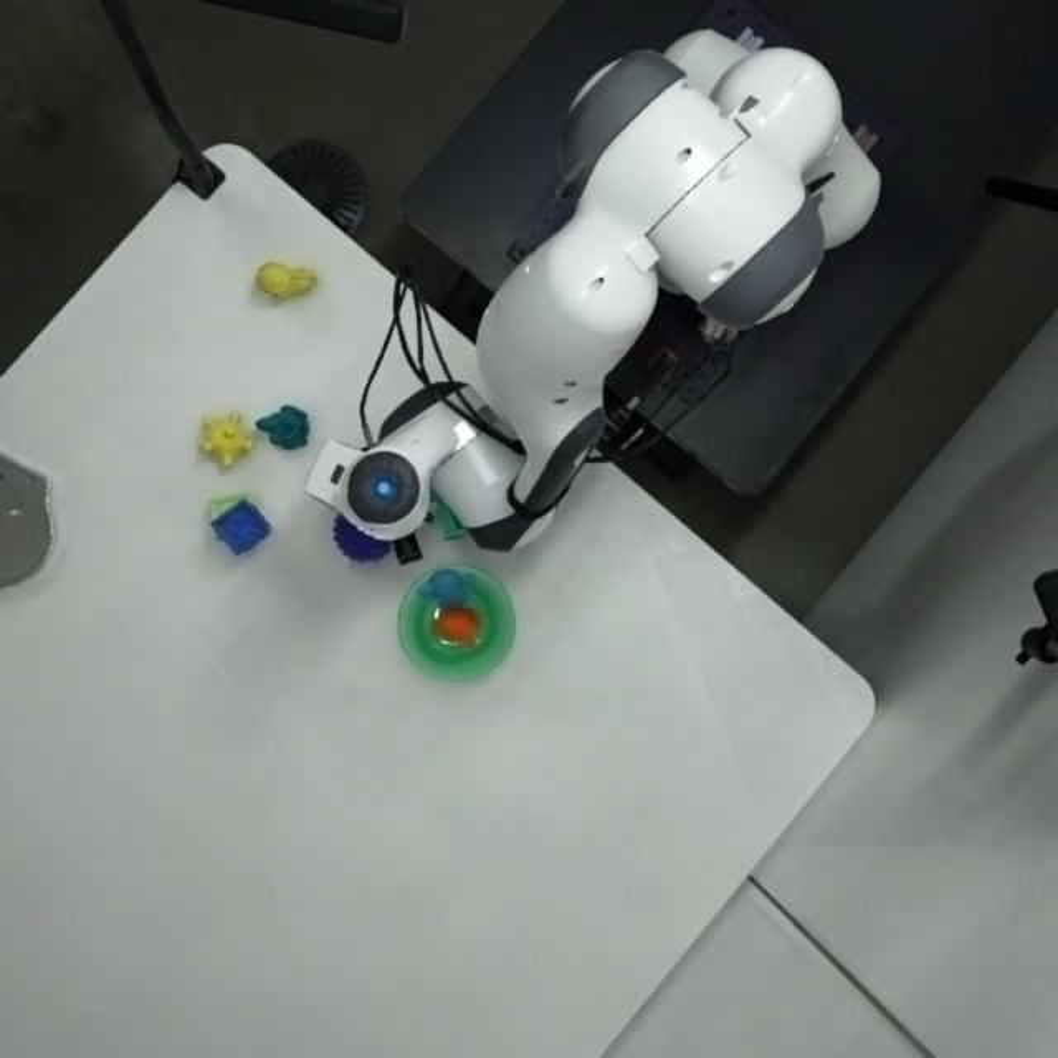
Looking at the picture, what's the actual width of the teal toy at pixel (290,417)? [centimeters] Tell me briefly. The breadth of the teal toy at pixel (290,417) is about 6cm.
